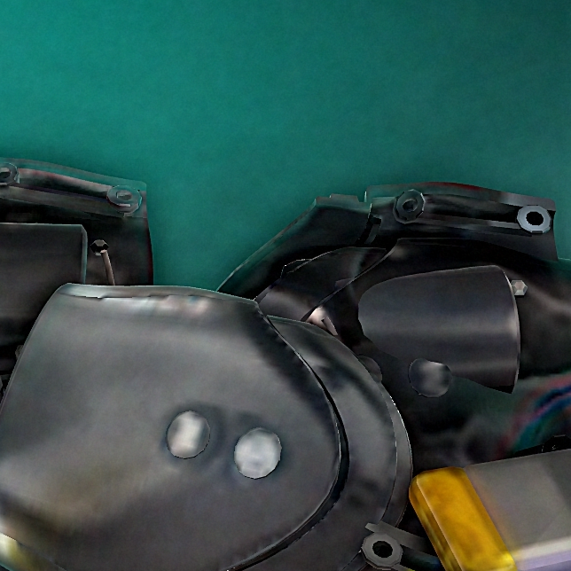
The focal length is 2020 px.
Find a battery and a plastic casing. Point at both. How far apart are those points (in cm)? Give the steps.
Battery: pixel (481, 505), depth ≈ 28.2 cm
Plastic casing: pixel (193, 464), depth ≈ 29.0 cm
Gap in the image plane ≈ 4.0 cm
Depth gap = 29.0 - 28.2 = 0.8 cm
Straight-line distance = √(gap in the image plane² + depth gap²) = √(4.0² + 0.8²) = 4.1 cm
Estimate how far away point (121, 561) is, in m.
0.291
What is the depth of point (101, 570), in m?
0.292
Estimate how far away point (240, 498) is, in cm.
28.7
